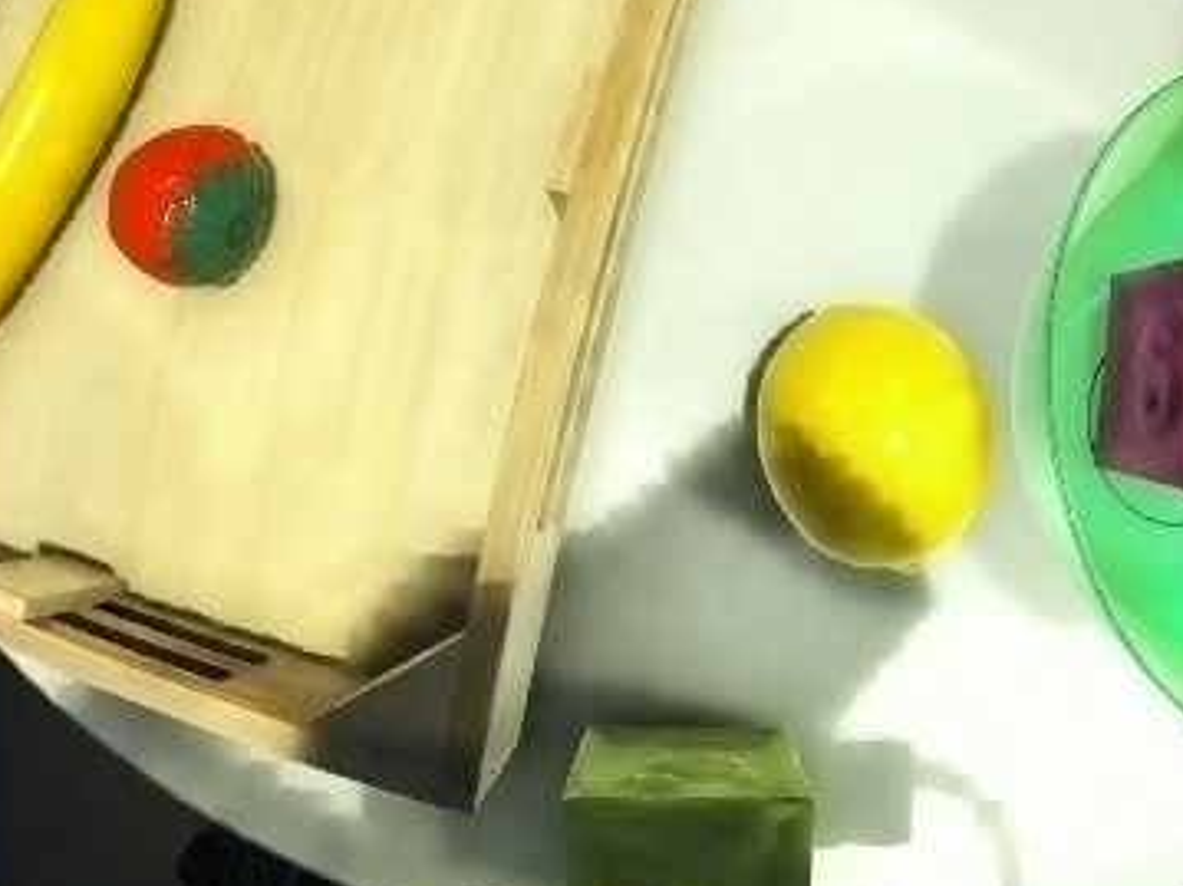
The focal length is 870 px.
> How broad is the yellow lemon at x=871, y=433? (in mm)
57 millimetres
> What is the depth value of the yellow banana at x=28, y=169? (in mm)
187 millimetres
